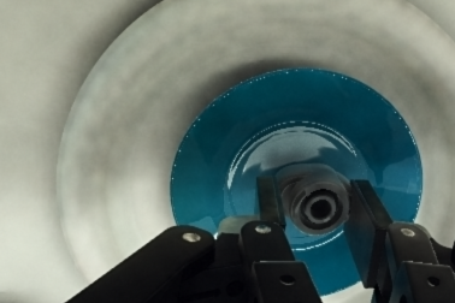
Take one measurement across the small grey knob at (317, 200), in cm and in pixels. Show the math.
Actual size ≈ 2.5 cm
Edges: (309, 163), (325, 234)
Size in the image = √((325 - 309)² + (234 - 163)²) = 73 px
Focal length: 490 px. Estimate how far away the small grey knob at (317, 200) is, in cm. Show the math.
Distance from the camera = focal length · actual size / size in the image = 490 · 2.5 / 73 = 16.8 cm
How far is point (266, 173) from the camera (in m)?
0.191
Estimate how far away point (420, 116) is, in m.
0.180
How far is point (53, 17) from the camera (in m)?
0.177
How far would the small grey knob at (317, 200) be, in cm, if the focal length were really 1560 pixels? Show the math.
Distance from the camera = focal length · actual size / size in the image = 1560 · 2.5 / 73 = 53.4 cm
